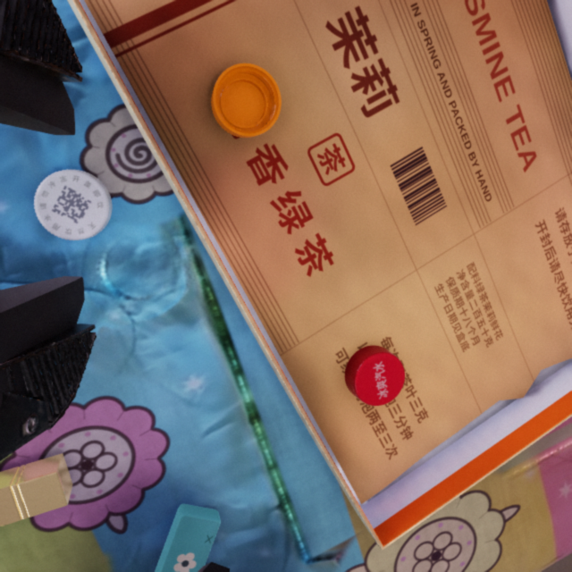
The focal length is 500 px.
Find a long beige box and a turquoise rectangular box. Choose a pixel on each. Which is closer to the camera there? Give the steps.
Long beige box: at (39, 487), depth: about 22.1 cm
Turquoise rectangular box: at (178, 551), depth: about 25.2 cm
Compare the depths: 22.1 < 25.2
Answer: long beige box
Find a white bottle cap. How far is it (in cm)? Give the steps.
Location: (82, 217)
Opposite edges: (73, 169), (73, 240)
Span in pixels = 240 - 169 = 71 px
True span: about 3.0 cm
Distance from the camera = focal length * true span / span in pixels = 500 * 3.0 / 71 = 21.1 cm
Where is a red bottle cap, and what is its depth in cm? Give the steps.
Location: (366, 377)
Opposite edges: (353, 354), (395, 396)
Span in pixels = sqrt((395 - 353)^2 + (396 - 354)^2) = 59 px
True span: about 3.2 cm
Distance from the camera = focal length * true span / span in pixels = 500 * 3.2 / 59 = 27.1 cm
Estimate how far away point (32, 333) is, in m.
0.144
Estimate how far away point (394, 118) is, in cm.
25.5
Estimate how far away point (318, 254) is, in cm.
25.5
